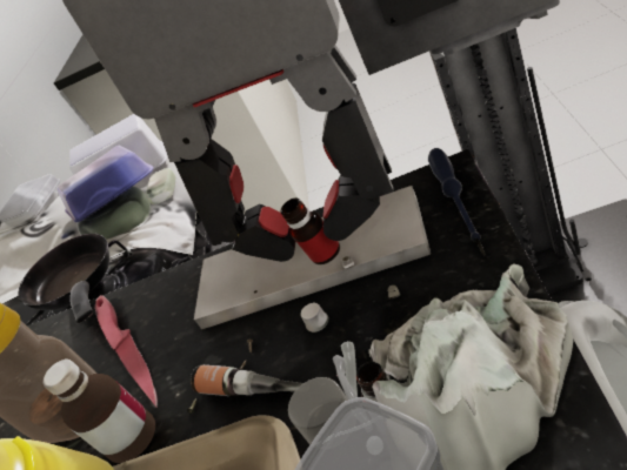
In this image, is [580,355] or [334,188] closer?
[580,355]

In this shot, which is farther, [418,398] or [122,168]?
[122,168]

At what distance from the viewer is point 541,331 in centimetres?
46.3

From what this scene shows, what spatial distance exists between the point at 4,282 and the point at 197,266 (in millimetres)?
526

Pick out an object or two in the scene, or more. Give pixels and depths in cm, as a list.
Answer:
- purple box (119,170): 104.3 cm
- black frying pan (46,286): 95.6 cm
- pink knife (128,346): 70.3 cm
- small brown bottle (325,248): 56.7 cm
- brown syrup bottle (121,418): 55.7 cm

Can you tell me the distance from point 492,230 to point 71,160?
84.4 cm

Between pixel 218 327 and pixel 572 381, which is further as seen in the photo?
pixel 218 327

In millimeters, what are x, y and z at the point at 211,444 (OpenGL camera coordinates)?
(-88, -181, -533)

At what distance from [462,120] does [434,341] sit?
72.6 cm

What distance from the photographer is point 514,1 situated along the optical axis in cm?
69.4

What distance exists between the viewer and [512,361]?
45.9 centimetres

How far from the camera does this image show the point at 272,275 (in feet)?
2.18

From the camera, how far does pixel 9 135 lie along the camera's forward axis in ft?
5.75

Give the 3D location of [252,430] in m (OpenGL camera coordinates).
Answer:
(-0.052, -0.166, -0.524)

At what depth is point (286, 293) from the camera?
0.64 m

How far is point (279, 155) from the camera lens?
2422mm

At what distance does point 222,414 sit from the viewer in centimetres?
57.6

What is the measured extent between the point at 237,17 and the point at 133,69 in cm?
9.2
